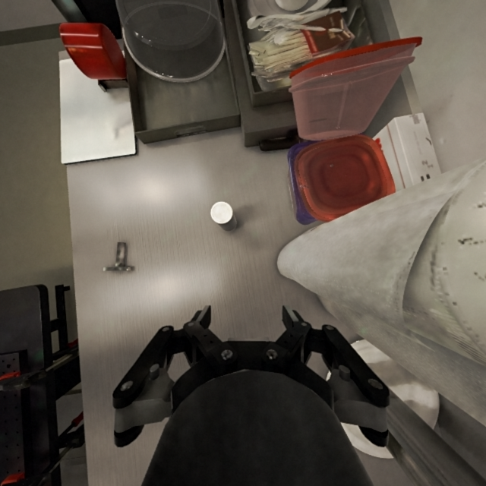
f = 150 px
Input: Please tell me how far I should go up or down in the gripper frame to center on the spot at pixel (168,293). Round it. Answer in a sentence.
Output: In the gripper frame, the vertical correction needed to align with the spot at pixel (168,293) is 4 centimeters down.
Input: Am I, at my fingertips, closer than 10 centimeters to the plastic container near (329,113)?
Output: no
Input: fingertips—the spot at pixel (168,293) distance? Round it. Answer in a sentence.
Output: Right now, the spot at pixel (168,293) is 25 centimeters from the gripper tips.
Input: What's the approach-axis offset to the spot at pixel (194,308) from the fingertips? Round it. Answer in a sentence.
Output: Depth-wise, along the approach, the spot at pixel (194,308) lies in front of the fingers by 16 centimeters.
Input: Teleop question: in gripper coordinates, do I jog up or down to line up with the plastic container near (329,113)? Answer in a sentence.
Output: In the gripper's frame, pointing straight at the plastic container near (329,113) requires the gripper to move up.
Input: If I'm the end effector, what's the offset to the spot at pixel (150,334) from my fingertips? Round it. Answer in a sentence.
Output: For the jaws to reach the spot at pixel (150,334), they need to travel 22 centimeters to the left, 14 centimeters down and 16 centimeters forward.
